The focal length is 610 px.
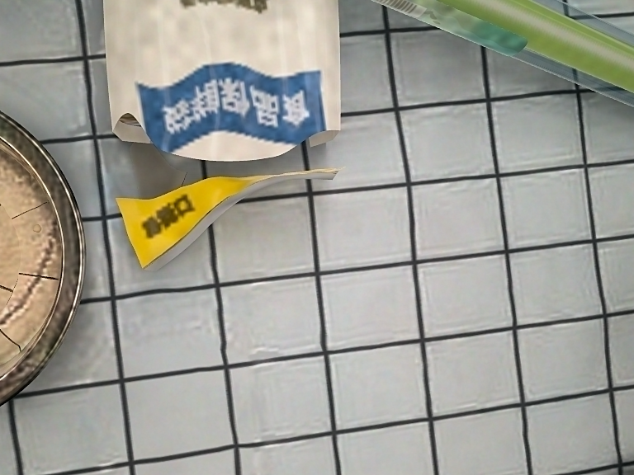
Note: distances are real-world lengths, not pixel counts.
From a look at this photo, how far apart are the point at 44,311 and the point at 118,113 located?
0.087m

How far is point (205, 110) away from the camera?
0.806 feet

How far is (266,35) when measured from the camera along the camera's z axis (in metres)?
0.243

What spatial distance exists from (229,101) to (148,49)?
36 millimetres

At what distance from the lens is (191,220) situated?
246 mm

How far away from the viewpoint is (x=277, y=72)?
9.57 inches

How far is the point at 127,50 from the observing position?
0.239m

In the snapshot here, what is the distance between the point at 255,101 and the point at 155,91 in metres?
0.039

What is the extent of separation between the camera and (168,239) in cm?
24.6

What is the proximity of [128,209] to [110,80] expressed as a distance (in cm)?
5.2

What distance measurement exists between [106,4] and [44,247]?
102 mm

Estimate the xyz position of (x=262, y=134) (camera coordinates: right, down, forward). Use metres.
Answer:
(-0.022, -0.042, 0.246)

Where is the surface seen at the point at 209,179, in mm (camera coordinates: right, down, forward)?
(-43, -23, 245)

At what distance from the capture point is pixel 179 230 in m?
0.246

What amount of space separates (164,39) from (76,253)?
9.0 cm

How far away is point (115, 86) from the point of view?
9.53 inches

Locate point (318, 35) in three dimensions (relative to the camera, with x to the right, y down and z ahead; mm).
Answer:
(1, -81, 246)

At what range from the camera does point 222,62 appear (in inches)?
9.69
